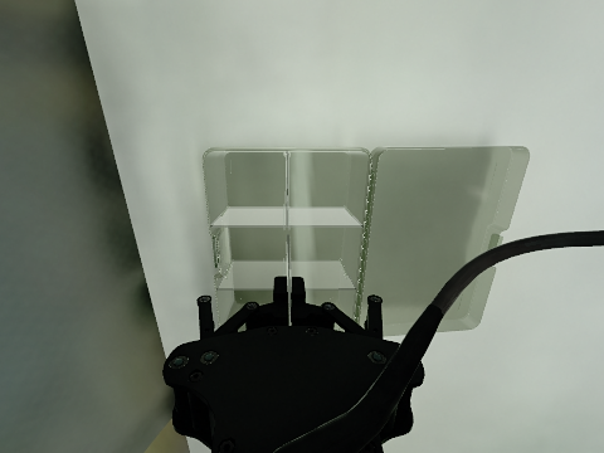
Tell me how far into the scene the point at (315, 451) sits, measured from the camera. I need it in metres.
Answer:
It's about 0.035 metres away.
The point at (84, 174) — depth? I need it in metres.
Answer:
About 0.227 metres.
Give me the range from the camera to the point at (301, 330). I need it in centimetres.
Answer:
10.8 centimetres.
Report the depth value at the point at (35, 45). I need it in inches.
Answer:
Somewhere near 6.9 inches.
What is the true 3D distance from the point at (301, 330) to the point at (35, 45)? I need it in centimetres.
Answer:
About 26.3 centimetres, straight-line.
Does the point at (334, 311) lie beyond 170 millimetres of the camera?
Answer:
no
